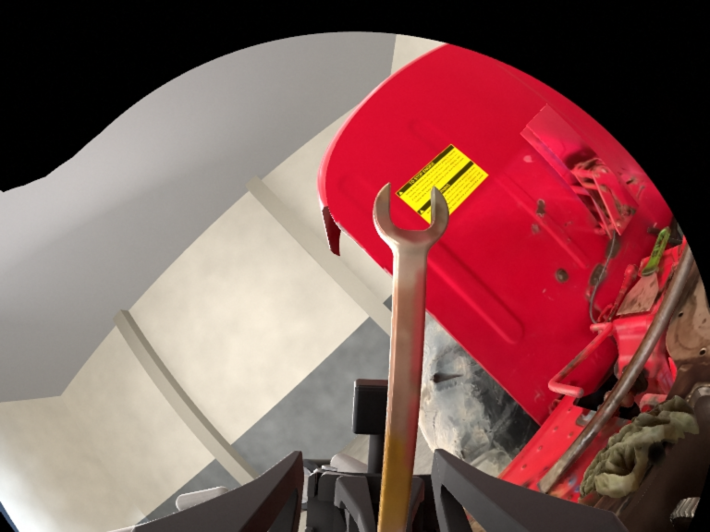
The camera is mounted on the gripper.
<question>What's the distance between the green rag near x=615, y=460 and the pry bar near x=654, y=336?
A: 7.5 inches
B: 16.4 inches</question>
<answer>A: 7.5 inches</answer>
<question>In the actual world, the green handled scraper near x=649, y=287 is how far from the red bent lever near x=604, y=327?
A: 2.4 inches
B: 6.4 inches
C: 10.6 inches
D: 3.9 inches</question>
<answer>D: 3.9 inches</answer>
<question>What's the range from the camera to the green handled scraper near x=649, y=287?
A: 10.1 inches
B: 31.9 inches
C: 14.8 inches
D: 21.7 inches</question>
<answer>C: 14.8 inches</answer>
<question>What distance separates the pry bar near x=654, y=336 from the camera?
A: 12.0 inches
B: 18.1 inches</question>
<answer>A: 12.0 inches</answer>
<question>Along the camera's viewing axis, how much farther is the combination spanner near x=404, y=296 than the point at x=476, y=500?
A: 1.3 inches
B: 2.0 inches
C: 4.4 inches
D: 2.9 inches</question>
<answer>D: 2.9 inches</answer>
